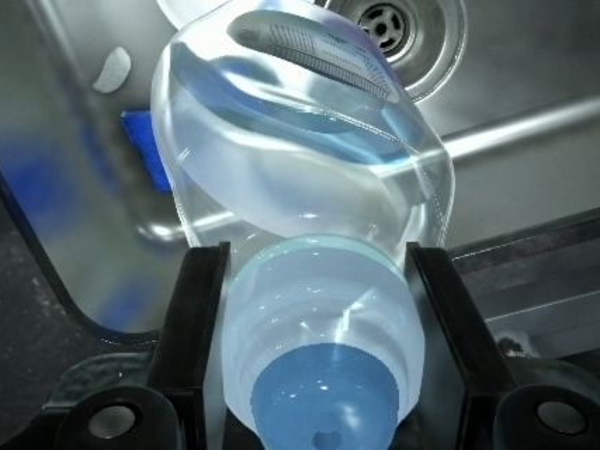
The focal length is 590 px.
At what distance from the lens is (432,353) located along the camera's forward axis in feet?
0.272

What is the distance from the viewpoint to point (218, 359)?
0.271 feet

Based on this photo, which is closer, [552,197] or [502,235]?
[502,235]

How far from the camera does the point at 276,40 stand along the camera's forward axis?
0.621 feet

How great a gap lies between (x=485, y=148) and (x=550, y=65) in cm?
8.0

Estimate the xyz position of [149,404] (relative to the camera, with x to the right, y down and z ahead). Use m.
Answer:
(-0.015, 0.018, 0.060)

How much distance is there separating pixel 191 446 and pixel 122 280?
0.416 m

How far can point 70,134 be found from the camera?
0.464 metres

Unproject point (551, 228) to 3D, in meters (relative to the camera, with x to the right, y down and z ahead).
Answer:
(0.158, 0.002, 0.373)

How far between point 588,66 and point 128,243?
0.404 metres

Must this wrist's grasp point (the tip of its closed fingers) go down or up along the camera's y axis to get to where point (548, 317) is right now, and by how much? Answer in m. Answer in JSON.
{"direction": "down", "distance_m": 0.045}

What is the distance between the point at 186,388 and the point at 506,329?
13.27 inches

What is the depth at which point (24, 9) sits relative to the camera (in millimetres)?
436

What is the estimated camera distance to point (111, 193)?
1.635ft

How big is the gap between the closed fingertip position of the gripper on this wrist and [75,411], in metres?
0.054

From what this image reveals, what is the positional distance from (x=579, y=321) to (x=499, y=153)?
16.7 centimetres

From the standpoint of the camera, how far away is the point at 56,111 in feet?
1.483

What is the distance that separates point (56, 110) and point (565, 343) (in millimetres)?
401

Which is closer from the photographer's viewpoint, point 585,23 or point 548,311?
point 548,311

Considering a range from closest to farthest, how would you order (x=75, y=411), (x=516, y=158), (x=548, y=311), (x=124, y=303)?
(x=75, y=411) → (x=548, y=311) → (x=124, y=303) → (x=516, y=158)

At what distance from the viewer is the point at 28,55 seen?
0.434 m

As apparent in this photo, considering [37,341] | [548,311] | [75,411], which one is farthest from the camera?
[37,341]

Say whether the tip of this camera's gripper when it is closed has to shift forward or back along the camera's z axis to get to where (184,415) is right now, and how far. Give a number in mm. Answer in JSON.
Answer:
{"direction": "back", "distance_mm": 38}

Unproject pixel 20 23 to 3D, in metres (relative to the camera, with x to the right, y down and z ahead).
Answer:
(-0.208, -0.150, 0.433)

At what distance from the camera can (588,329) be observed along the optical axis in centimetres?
37.2

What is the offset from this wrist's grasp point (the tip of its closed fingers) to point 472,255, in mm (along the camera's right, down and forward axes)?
(107, 7, 271)

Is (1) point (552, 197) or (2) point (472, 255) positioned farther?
(1) point (552, 197)
